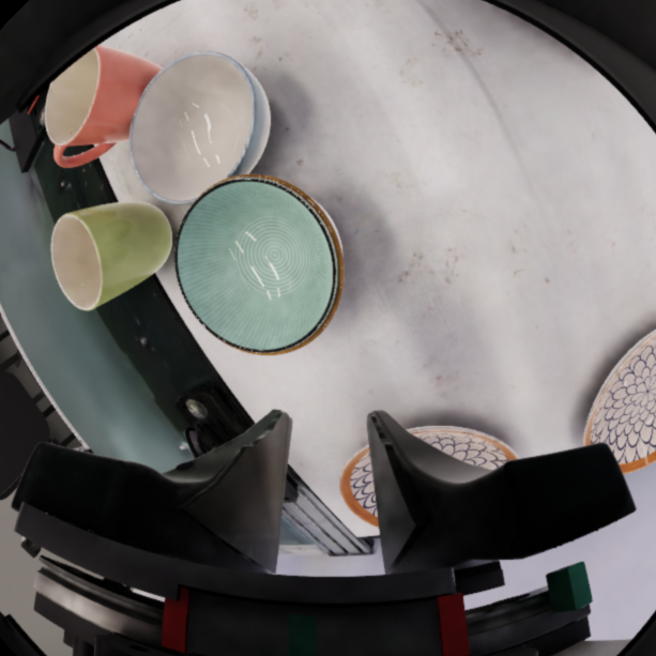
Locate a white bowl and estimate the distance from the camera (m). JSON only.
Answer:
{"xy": [204, 91], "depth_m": 0.194}

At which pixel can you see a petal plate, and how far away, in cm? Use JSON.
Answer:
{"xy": [650, 421], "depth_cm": 22.4}

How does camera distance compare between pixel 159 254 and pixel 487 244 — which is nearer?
pixel 487 244

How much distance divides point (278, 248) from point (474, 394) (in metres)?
0.22

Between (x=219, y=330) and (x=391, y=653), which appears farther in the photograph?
(x=219, y=330)

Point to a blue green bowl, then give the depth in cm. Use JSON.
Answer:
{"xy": [277, 249], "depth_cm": 22.8}

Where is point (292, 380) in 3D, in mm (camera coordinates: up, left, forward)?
(-53, 36, 317)

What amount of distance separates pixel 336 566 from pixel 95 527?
1.979 feet

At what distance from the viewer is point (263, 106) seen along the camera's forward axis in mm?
169

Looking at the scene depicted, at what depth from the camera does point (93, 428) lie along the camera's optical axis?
503 mm

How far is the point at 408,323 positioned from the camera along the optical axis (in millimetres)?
262

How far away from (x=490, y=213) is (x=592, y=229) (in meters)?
0.09

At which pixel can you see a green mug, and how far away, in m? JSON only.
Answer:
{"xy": [121, 256], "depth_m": 0.205}

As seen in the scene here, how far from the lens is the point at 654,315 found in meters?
0.19

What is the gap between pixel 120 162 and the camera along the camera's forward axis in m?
0.26

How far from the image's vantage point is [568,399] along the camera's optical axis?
0.25 meters

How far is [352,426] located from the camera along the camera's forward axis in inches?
12.82

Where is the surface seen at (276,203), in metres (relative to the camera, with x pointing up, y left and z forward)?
(0.082, 0.035, 0.197)

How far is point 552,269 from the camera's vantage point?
0.686 feet

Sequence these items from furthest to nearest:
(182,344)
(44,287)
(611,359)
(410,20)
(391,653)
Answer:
1. (44,287)
2. (182,344)
3. (611,359)
4. (410,20)
5. (391,653)

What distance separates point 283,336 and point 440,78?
0.731 ft
